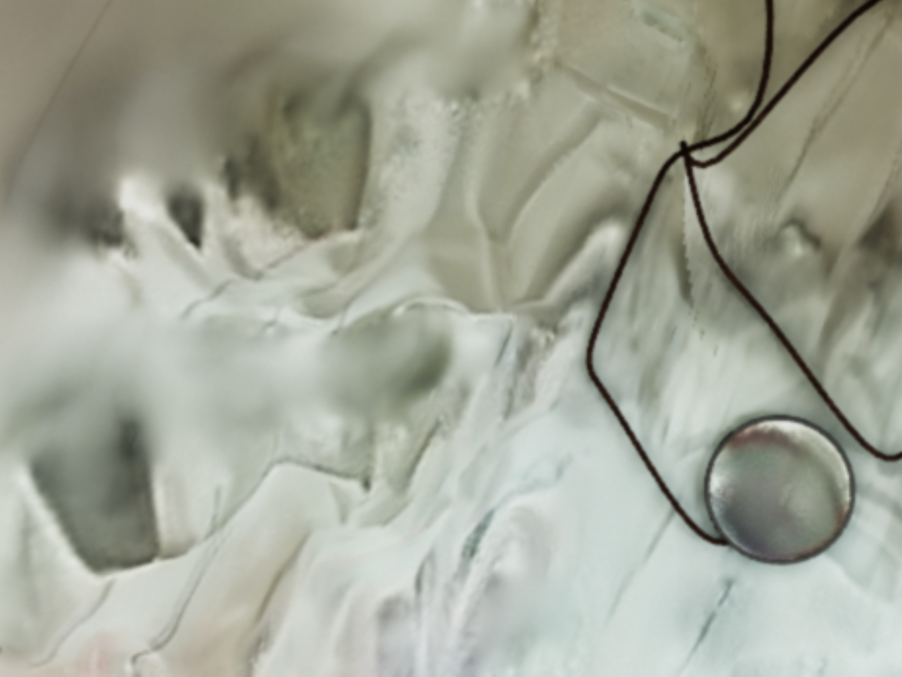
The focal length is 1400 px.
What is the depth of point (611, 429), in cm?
94.2
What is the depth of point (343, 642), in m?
0.912
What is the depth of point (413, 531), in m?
0.930
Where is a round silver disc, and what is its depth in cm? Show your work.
Pixel: (769, 470)
Edges: (779, 414), (779, 565)
Size in pixels = 565 - 414 = 151 px
Real size ≈ 9.8 cm
Depth = focal length · real size / size in pixels = 1400 · 9.8 / 151 = 90.9 cm
